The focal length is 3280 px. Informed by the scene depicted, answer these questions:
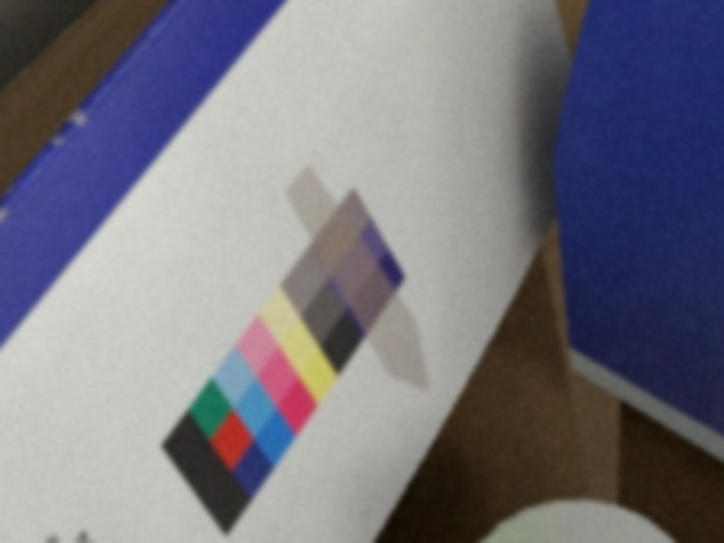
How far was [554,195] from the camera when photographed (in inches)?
16.47

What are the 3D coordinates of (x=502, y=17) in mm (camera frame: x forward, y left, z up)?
(404, -17, 31)

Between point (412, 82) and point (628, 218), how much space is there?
1.22 inches

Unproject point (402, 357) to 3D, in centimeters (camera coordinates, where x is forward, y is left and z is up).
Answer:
(39.3, -0.5, -1.0)

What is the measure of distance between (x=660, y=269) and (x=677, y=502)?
116 millimetres

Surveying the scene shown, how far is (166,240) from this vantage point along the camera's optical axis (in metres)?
0.363

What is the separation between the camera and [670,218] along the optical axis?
1.288 ft

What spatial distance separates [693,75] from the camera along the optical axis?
1.256 feet

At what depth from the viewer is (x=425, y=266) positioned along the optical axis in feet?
1.298

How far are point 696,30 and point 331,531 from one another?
72mm

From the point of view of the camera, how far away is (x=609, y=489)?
594 millimetres

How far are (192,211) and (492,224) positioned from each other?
0.054 metres

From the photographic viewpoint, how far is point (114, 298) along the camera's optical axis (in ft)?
1.174

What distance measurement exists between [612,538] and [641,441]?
0.142m

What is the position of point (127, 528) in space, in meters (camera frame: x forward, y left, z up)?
(0.360, 0.026, -0.028)

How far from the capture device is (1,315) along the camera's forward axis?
0.349 meters

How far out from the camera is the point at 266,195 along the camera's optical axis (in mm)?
373
